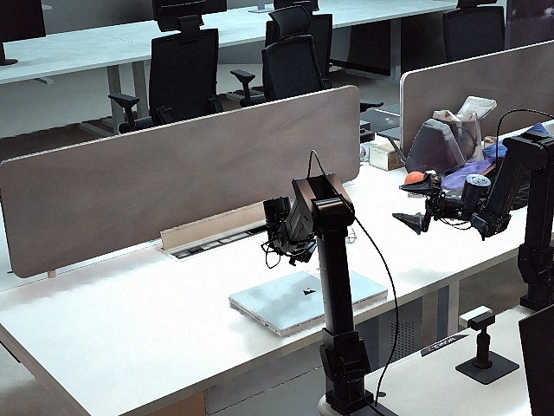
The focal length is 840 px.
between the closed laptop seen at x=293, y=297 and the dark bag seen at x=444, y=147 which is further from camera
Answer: the dark bag
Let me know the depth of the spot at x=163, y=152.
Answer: 2.36 metres
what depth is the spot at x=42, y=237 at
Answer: 2.21 metres
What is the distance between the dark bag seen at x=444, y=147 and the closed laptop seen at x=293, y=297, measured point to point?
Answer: 1.06 metres
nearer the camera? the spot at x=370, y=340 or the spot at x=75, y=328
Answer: the spot at x=75, y=328
